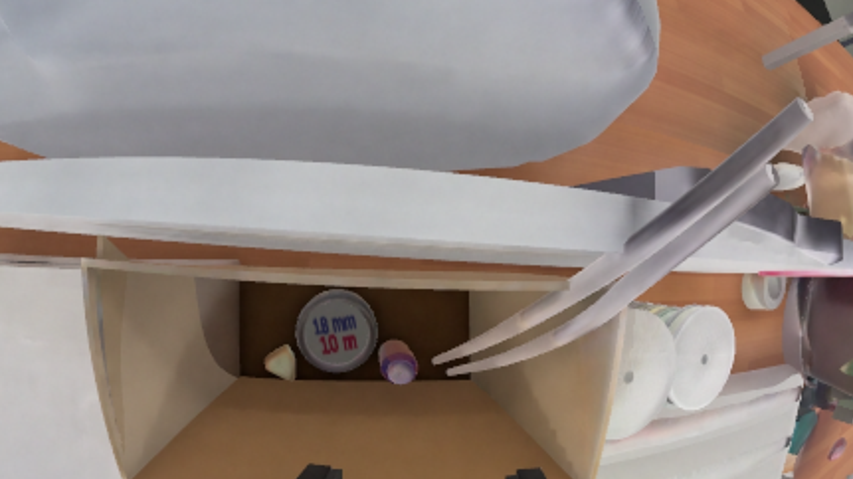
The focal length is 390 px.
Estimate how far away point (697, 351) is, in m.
0.193
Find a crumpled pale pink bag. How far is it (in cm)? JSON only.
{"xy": [832, 129], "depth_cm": 26.0}
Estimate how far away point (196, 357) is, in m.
0.194
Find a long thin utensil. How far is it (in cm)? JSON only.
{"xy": [537, 311], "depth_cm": 13.8}
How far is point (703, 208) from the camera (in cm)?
7.4
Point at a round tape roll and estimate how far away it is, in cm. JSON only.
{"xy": [321, 331], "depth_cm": 27.1}
